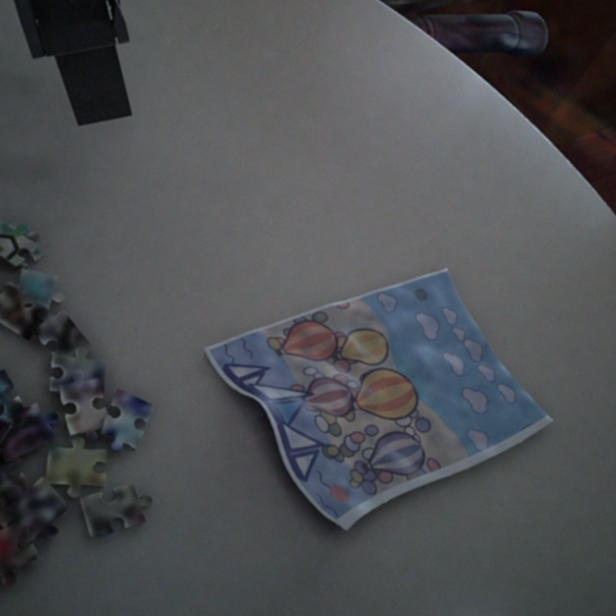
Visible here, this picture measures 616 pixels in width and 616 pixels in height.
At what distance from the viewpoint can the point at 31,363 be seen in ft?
1.034

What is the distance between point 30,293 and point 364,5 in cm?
30.8

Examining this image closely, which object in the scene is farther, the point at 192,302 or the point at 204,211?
the point at 204,211

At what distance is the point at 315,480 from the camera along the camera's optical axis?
0.321 metres

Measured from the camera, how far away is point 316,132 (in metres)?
0.443

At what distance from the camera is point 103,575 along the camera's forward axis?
0.281 meters

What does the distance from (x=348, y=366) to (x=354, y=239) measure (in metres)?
0.076

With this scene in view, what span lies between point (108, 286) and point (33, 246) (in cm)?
3.4

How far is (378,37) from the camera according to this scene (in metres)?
0.511

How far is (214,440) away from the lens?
0.322 metres

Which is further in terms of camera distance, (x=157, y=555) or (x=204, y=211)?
(x=204, y=211)

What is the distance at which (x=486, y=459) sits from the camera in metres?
0.353

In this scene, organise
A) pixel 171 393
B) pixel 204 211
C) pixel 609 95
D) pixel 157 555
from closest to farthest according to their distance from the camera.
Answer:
pixel 157 555 < pixel 171 393 < pixel 204 211 < pixel 609 95

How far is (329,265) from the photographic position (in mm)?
392

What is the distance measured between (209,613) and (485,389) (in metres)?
0.163

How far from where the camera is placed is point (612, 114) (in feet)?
6.219

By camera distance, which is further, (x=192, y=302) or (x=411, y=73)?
(x=411, y=73)

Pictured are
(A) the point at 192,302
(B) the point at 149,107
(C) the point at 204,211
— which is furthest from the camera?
(B) the point at 149,107

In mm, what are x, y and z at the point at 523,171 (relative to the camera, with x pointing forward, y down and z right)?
(483, -80, 126)

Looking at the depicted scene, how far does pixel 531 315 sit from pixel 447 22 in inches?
33.21

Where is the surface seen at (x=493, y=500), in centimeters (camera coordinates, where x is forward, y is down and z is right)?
(34.9, 8.1, 7.8)

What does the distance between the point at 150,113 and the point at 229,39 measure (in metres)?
0.083

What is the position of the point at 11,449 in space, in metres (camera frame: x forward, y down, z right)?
(0.289, 0.049, -0.103)
